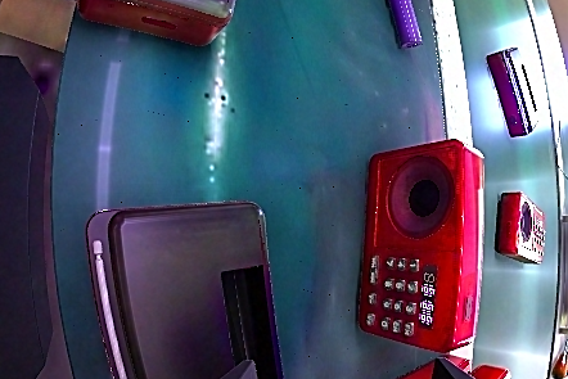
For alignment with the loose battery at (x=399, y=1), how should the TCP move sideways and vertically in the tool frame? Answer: 4.6 cm to the right, 16.8 cm up
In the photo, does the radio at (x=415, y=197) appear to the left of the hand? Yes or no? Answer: no
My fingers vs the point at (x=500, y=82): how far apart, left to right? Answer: 20.2 cm to the right
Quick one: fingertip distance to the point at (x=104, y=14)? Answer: approximately 16.9 cm
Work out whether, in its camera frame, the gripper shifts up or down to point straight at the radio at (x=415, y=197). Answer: up
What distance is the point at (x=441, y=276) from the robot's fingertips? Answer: approximately 8.5 cm
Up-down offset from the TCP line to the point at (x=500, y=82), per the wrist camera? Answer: 11.8 cm up
